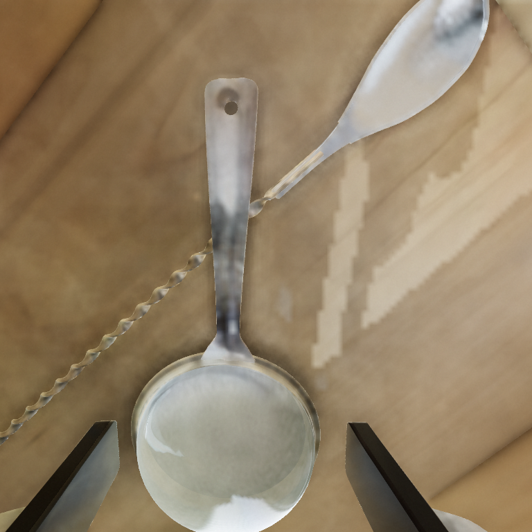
<question>What advance is still needed to bring the fingertips level with the spot at pixel 115,512? In mm, please.</question>
<answer>6 mm</answer>
<question>to point at the spot at pixel 167,528 how must the gripper move in left right and up down
(a) right 33 mm, up 67 mm
(b) left 33 mm, down 67 mm
(c) left 33 mm, up 67 mm
(d) right 33 mm, down 67 mm</question>
<answer>b</answer>
<question>State the up/down offset of the spot at pixel 115,512 from the gripper's pointing line in the gripper frame.
(a) up 56 mm
(b) down 56 mm</question>
<answer>b</answer>
<question>To get my fingers lined up with the spot at pixel 115,512, which way and how far do I move sideways?
(a) right 58 mm
(b) left 58 mm</question>
<answer>b</answer>
<question>How much does the wrist need to advance for the fingertips to be even with the spot at pixel 167,528? In mm, please.</question>
<answer>7 mm</answer>
